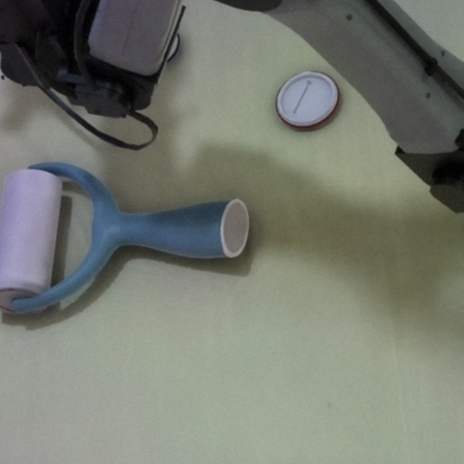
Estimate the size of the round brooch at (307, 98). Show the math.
True size ≈ 5.0 cm
Opposite edges: (284, 122), (330, 76)
Size in the image = sqrt((330 - 284)^2 + (122 - 76)^2) = 65 px
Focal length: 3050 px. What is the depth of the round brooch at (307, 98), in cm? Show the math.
Depth = focal length * true size / size in the image = 3050 * 5.0 / 65 = 234.6 cm
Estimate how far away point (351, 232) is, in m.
2.272
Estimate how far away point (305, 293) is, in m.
2.260
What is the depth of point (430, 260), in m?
2.238
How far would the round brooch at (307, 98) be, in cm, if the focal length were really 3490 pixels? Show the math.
Depth = focal length * true size / size in the image = 3490 * 5.0 / 65 = 268.5 cm
